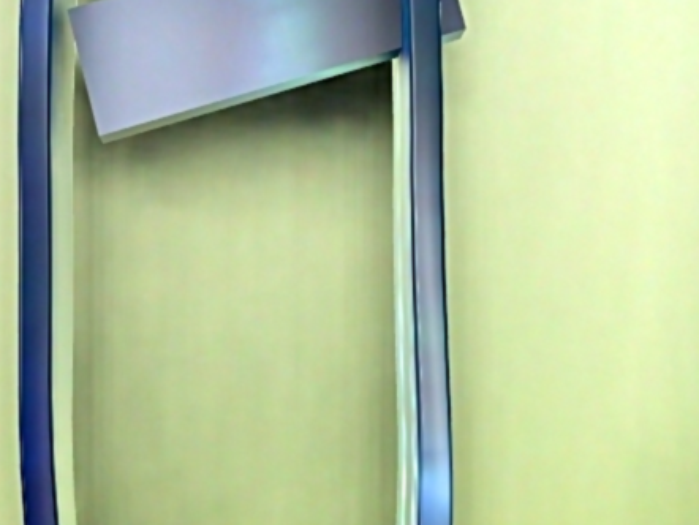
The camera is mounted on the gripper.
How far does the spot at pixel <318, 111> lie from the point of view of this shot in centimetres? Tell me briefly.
Estimated at 18.9 centimeters.
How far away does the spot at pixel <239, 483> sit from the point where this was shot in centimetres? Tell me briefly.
Roughly 18.3 centimeters.
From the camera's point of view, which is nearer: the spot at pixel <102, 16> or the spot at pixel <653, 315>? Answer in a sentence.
The spot at pixel <102, 16> is in front.
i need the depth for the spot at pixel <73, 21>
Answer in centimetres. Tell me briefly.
Depth: 16.2 centimeters.
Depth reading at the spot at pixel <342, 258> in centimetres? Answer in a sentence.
It's about 18.8 centimeters away.
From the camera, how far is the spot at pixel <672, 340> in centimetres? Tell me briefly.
Maybe 19.0 centimeters.
